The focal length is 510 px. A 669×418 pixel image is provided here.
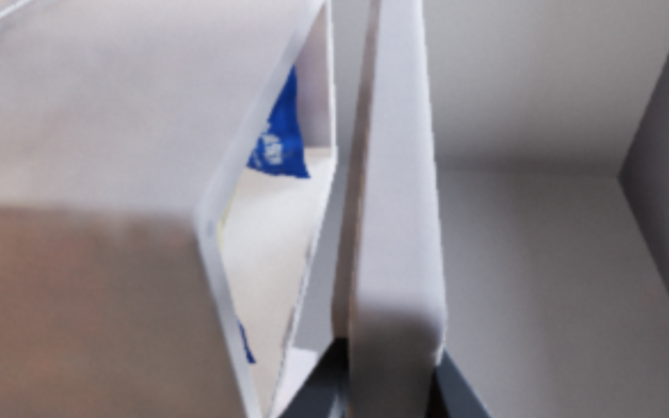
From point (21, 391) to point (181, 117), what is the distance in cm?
13.7

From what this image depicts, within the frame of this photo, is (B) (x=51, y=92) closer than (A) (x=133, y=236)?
No

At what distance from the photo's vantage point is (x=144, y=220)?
14.2cm

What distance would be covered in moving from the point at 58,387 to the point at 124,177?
0.107 meters

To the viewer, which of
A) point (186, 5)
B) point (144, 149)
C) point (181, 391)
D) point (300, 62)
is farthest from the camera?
point (300, 62)

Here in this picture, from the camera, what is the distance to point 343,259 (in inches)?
4.68

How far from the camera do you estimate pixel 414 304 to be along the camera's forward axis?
3.49 inches

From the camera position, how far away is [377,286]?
0.092 m

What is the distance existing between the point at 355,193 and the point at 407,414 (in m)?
0.059

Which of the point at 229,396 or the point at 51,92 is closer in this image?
the point at 229,396

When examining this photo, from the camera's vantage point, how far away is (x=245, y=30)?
0.824 feet

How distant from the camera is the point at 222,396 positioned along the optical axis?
0.617 feet

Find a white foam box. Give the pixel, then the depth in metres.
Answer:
(103,113), 0.192 metres

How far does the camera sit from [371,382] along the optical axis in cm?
9.6

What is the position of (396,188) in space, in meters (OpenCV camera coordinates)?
(0.013, -0.004, 0.114)

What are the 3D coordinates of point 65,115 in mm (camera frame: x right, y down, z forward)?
(-98, -33, 192)

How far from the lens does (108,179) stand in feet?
0.512

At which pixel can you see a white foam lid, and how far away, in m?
[396,165], 0.121 m
